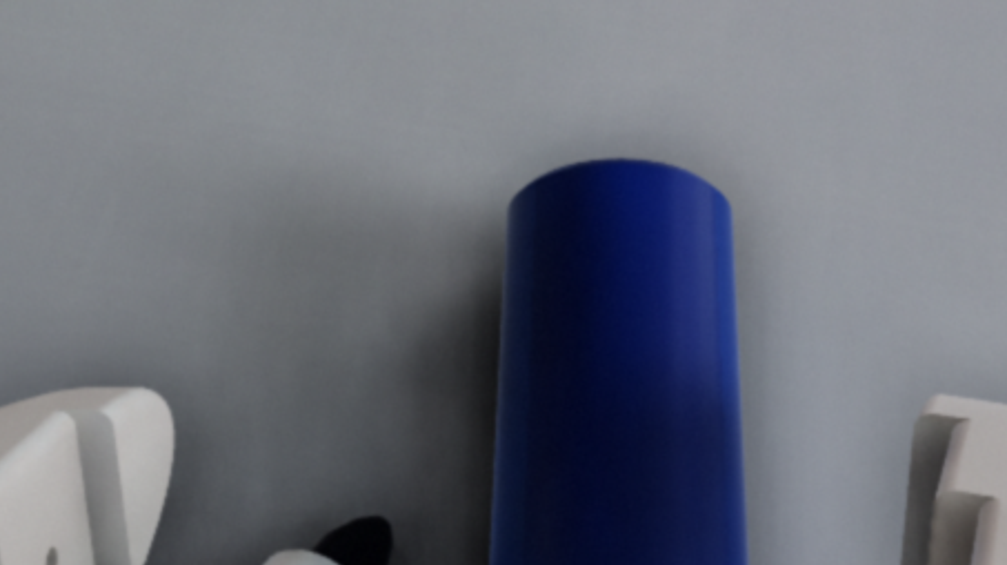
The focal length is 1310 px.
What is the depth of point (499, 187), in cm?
10.6
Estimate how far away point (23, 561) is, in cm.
6.2
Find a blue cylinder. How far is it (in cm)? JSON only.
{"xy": [587, 523], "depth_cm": 7.7}
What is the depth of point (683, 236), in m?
0.087
